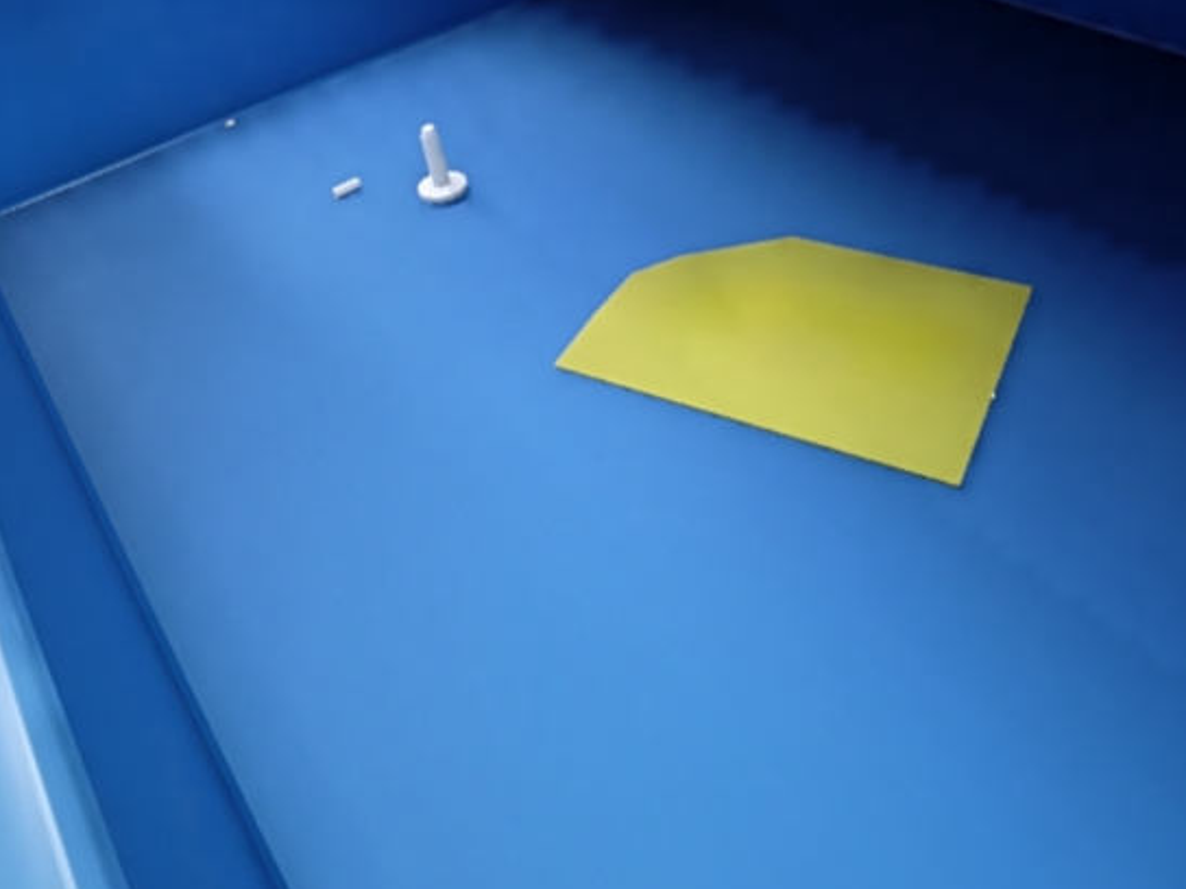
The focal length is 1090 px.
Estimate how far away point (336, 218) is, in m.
0.340
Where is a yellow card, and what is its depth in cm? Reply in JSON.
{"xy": [884, 356], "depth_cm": 25.5}
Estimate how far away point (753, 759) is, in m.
0.184
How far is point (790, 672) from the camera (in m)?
0.196
